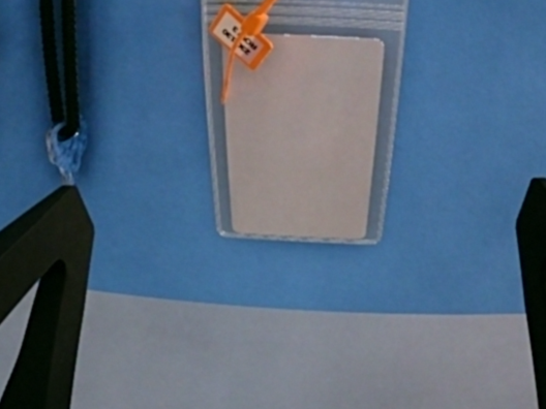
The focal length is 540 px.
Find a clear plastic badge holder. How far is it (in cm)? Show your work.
Location: (339, 68)
Edge pixels: (202, 29), (404, 39)
Size in pixels = √((404 − 202)² + (39 − 29)²) = 202 px
True size ≈ 6.7 cm
Depth = focal length × true size / size in pixels = 540 × 6.7 / 202 = 17.9 cm
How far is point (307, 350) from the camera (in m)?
0.252
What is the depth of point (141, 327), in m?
0.243
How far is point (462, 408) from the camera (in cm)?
28.1
